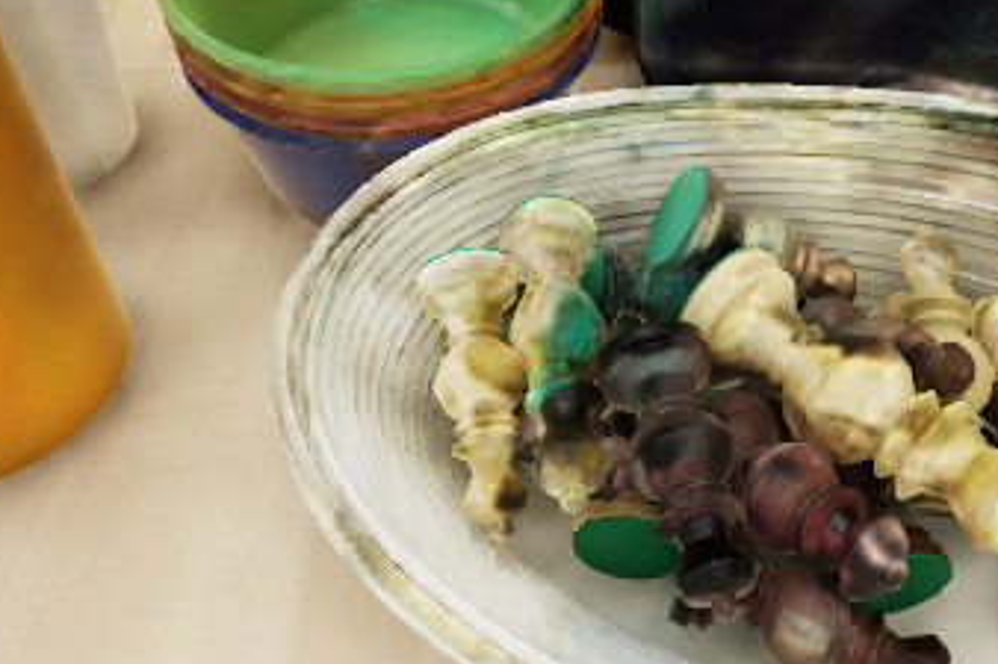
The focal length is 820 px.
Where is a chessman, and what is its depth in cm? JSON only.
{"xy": [801, 520], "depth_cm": 15.9}
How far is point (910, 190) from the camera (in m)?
0.219
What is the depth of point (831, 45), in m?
0.223
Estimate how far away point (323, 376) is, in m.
0.161
